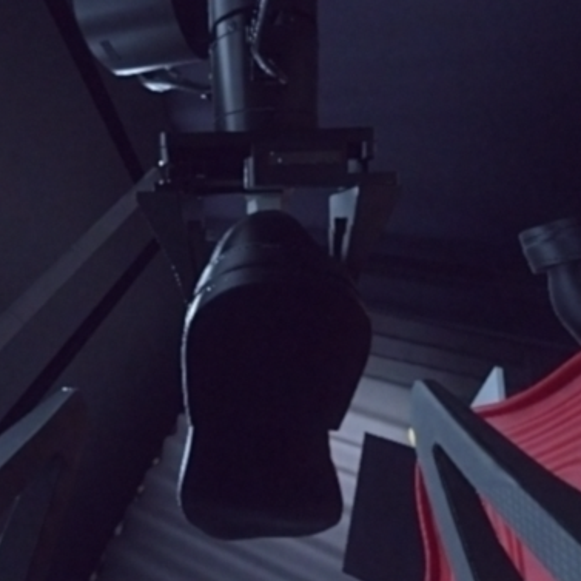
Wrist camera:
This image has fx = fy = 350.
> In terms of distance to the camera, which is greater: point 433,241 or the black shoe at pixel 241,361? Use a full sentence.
Of point 433,241 and the black shoe at pixel 241,361, the one farther from the camera is point 433,241.
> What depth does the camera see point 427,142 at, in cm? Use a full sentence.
In this image, the depth of point 427,142 is roughly 138.7 cm.
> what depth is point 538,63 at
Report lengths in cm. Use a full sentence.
From the lens, point 538,63 is about 110.0 cm away.
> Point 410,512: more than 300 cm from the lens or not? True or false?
false
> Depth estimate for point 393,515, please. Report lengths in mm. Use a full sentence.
Point 393,515 appears at a camera distance of 1621 mm.
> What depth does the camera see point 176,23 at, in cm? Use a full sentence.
In camera coordinates, point 176,23 has a depth of 16.0 cm.
